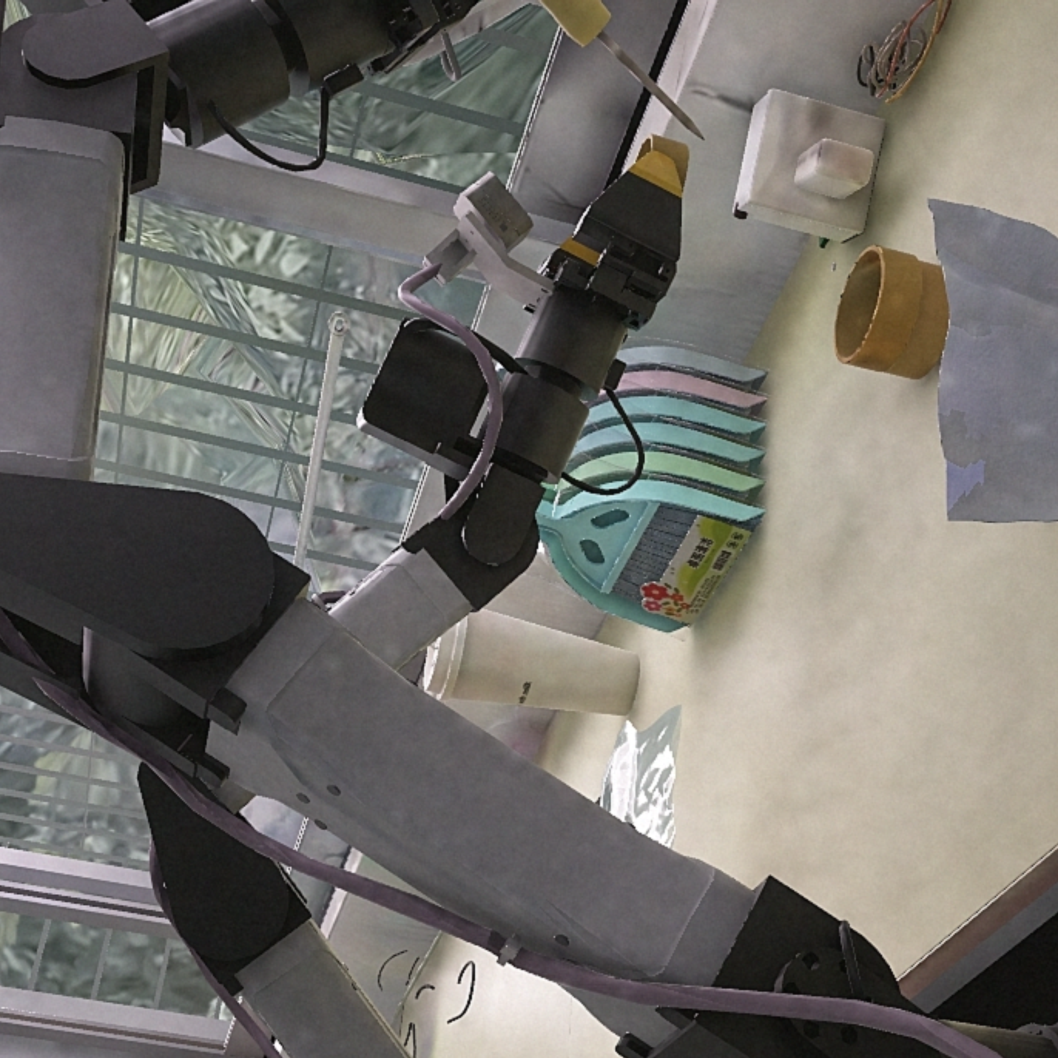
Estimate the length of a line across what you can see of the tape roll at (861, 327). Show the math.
Real span ≈ 6.7 cm
Opposite edges: (863, 368), (892, 250)
Span in the image = sqrt((892 - 863)^2 + (368 - 250)^2) = 122 px
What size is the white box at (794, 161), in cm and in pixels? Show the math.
Real span ≈ 8.9 cm
Opposite edges: (744, 150), (874, 181)
Span in the image = sqrt((874 - 744)^2 + (181 - 150)^2) = 134 px
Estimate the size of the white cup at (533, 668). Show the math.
Real span ≈ 16.1 cm
Opposite edges: (462, 652), (636, 691)
Span in the image = sqrt((636 - 462)^2 + (691 - 652)^2) = 178 px
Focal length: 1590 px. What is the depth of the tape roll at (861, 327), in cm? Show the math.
Depth = focal length * real span / span in the image = 1590 * 6.7 / 122 = 87.3 cm
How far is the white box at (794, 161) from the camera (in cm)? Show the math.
Depth = focal length * real span / span in the image = 1590 * 8.9 / 134 = 105.6 cm
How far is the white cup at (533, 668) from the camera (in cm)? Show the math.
Depth = focal length * real span / span in the image = 1590 * 16.1 / 178 = 143.8 cm
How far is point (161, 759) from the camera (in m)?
0.59
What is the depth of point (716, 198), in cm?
115.3
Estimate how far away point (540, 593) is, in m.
1.55
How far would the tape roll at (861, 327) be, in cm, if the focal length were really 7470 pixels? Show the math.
Depth = focal length * real span / span in the image = 7470 * 6.7 / 122 = 410.2 cm
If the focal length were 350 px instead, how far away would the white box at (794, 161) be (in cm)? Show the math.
Depth = focal length * real span / span in the image = 350 * 8.9 / 134 = 23.2 cm
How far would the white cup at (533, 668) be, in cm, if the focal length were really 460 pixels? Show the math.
Depth = focal length * real span / span in the image = 460 * 16.1 / 178 = 41.6 cm
